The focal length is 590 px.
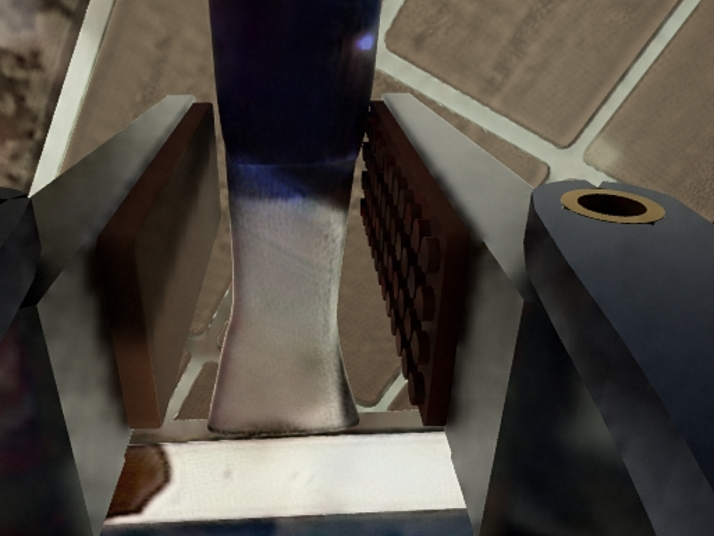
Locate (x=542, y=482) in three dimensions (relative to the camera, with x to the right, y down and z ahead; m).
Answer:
(0.013, 0.015, 0.043)

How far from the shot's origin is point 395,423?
12.9cm

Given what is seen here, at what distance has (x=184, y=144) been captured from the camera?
0.229 feet

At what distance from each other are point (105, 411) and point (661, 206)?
0.044m

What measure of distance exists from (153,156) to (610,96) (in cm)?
14.1

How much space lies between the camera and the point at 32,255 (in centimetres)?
3.7

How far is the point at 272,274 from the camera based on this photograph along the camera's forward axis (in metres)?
0.102

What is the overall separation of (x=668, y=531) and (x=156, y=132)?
6.6 cm

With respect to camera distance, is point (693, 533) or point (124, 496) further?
point (124, 496)

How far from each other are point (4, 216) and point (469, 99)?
0.144 meters

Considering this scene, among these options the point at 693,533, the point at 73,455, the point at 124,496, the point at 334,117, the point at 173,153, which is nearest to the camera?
the point at 693,533

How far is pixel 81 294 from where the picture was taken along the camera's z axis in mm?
42

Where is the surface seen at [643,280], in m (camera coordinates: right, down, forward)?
(0.014, 0.001, 0.030)

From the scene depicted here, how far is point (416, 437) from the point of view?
12.7 cm

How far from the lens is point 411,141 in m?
0.072

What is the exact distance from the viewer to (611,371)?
0.026m

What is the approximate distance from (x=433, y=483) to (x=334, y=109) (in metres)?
0.087

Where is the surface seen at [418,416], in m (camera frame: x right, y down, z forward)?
(0.013, 0.033, 0.131)

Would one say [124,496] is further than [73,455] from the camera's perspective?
Yes

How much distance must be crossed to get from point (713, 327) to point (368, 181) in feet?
0.228

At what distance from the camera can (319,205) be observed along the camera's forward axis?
0.095 meters

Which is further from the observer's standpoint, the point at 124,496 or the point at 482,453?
the point at 124,496

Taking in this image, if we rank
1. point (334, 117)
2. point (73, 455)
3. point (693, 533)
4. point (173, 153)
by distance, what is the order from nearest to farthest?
point (693, 533) < point (73, 455) < point (173, 153) < point (334, 117)
